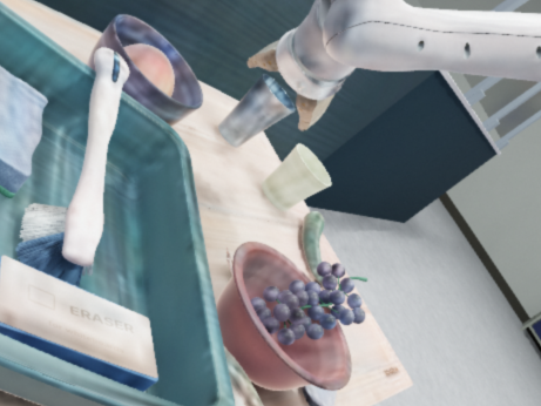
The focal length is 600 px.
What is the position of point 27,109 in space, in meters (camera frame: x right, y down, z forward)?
(-0.209, -0.081, 0.483)

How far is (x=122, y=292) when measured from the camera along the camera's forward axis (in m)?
0.491

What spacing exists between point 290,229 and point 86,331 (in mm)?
539

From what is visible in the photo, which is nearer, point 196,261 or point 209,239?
point 196,261

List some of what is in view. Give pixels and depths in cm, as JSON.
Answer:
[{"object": "light green cup", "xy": [286, 176], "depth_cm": 88.0}, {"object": "dark purple grapes", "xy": [301, 320], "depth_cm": 55.9}, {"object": "white brush", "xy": [65, 245], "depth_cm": 41.2}]

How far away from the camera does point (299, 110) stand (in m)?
0.788

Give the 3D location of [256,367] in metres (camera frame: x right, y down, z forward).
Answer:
(-0.015, 0.145, 0.518)

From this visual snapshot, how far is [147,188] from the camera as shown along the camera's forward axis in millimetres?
596

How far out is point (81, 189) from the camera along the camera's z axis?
17.63 inches

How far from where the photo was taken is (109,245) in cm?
51.6

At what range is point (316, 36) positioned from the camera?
0.622 meters

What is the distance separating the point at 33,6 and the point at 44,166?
0.282 meters

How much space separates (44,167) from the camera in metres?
0.508

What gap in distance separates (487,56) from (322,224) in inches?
16.45

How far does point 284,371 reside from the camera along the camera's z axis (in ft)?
1.668

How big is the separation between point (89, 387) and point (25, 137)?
234 millimetres
